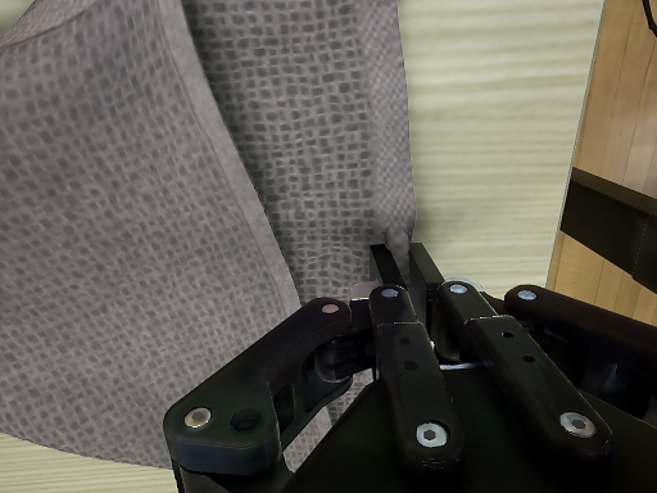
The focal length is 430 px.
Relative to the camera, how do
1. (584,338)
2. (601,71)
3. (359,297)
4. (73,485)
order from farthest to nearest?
(601,71) > (73,485) > (359,297) > (584,338)

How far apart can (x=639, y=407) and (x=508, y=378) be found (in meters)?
0.048

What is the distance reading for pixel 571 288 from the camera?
42.47 inches

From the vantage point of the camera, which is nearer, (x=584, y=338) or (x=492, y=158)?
(x=584, y=338)

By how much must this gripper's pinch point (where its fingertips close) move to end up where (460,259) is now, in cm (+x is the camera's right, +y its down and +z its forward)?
(3.3, -0.2, 2.3)

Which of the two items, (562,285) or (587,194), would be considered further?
(562,285)

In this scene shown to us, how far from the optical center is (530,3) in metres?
0.156

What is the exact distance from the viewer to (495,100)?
0.555ft

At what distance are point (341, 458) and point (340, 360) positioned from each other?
0.145 feet

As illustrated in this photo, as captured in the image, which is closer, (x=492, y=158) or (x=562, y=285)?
(x=492, y=158)

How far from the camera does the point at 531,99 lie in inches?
6.71

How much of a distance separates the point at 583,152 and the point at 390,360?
3.355 feet

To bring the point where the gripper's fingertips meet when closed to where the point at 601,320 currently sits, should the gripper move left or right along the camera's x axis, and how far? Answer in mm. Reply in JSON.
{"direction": "right", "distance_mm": 42}

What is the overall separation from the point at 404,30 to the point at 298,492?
0.487ft

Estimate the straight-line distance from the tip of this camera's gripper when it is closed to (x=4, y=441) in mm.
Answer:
212

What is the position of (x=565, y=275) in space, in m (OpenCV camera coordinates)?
(0.579, 0.071, 1.061)

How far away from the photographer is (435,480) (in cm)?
7.1

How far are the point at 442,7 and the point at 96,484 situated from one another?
0.282 metres

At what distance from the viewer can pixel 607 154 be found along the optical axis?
0.943 m

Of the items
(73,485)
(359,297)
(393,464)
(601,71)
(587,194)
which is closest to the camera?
(393,464)

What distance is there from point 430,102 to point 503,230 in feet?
0.221

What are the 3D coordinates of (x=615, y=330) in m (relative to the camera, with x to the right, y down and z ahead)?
(0.070, 0.020, 0.106)

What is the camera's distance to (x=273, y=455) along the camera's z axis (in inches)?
3.33

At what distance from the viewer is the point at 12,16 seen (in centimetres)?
14.3

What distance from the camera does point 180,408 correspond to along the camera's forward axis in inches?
3.49

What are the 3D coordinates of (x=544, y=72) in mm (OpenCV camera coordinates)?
(83, -67, 167)

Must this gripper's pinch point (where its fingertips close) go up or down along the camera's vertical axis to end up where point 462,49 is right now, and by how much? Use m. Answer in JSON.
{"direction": "up", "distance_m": 0.081}
